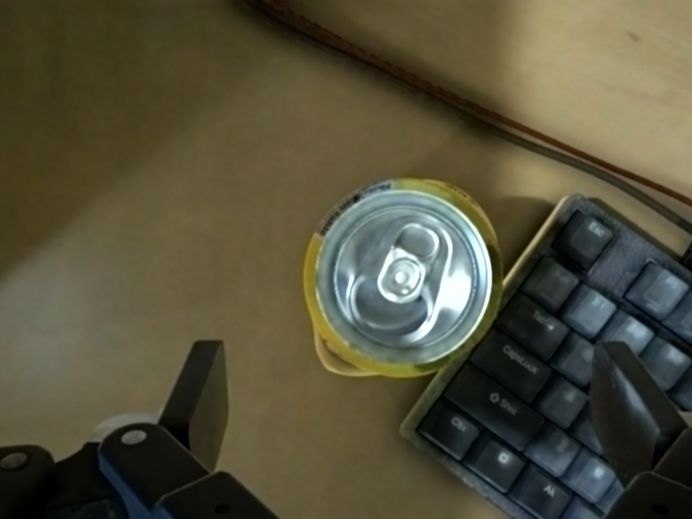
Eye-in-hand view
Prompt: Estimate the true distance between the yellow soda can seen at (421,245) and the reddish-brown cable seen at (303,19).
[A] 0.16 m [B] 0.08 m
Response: A

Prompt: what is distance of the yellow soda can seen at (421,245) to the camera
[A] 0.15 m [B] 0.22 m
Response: B

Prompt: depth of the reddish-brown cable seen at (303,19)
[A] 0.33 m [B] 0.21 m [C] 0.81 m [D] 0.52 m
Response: A

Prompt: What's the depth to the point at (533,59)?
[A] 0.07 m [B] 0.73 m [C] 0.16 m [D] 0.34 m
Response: D

